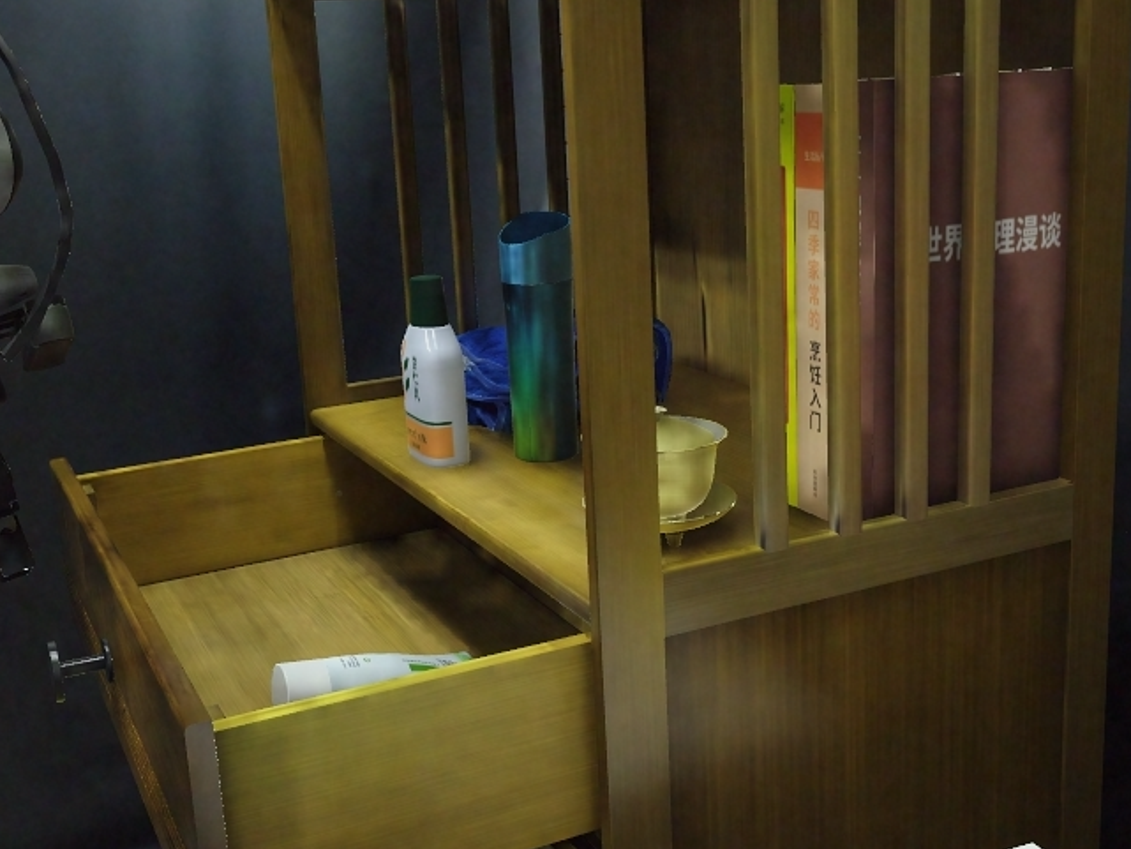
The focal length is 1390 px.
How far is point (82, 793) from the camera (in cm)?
195.2
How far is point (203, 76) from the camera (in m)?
1.852
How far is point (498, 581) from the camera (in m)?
1.262
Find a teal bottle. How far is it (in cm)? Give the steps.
Pixel: (542, 376)
Edges: (537, 284), (550, 462)
Size in pixels = sqrt((550 - 537)^2 + (462 - 284)^2) = 178 px
Real size: about 14.6 cm
Distance = focal length * real size / size in pixels = 1390 * 14.6 / 178 = 114.0 cm
